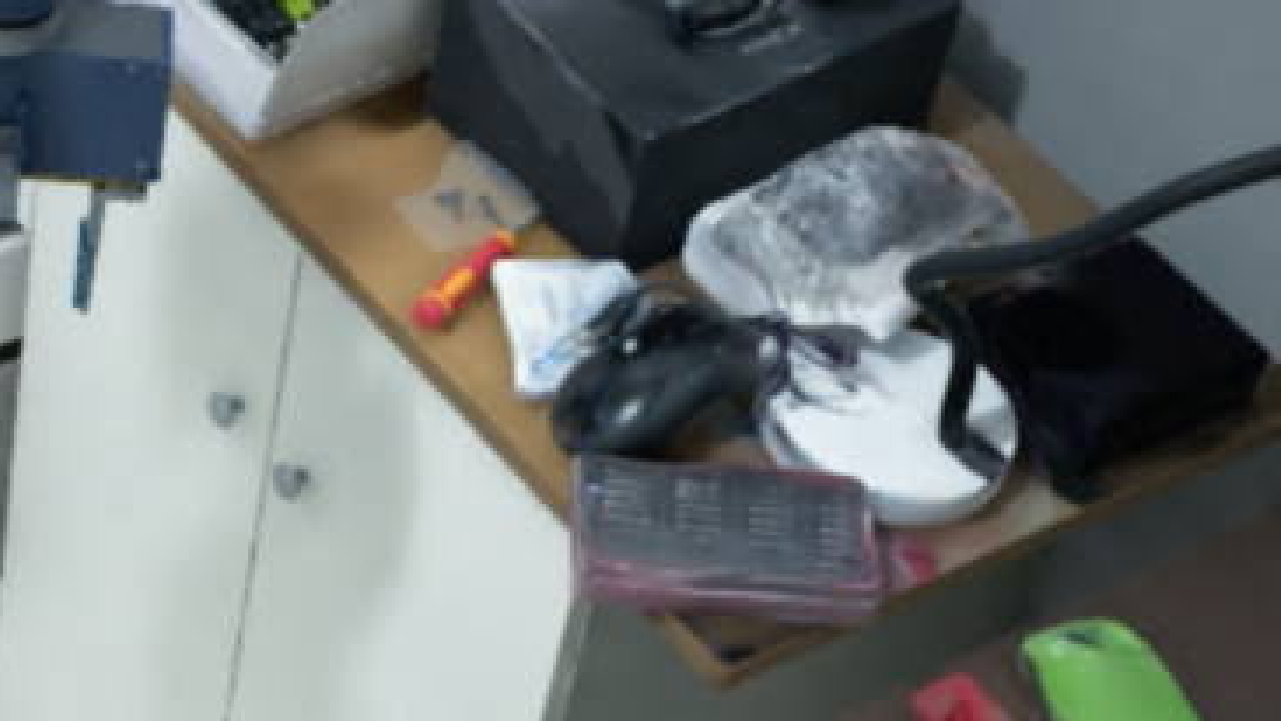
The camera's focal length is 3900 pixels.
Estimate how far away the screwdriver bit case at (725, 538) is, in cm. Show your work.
Actual size ≈ 16.1 cm
Opposite edges: (571, 526), (878, 550)
Apparent size = √((878 − 571)² + (550 − 526)²) = 308 px
Depth = focal length × actual size / apparent size = 3900 × 16.1 / 308 = 203.9 cm
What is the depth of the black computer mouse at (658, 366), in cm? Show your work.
Actual size ≈ 14.0 cm
Opposite edges: (553, 398), (797, 326)
Apparent size = √((797 − 553)² + (398 − 326)²) = 254 px
Depth = focal length × actual size / apparent size = 3900 × 14.0 / 254 = 215.0 cm
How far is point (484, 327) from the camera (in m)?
2.168
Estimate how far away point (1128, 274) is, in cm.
217.8
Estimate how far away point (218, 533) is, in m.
2.485
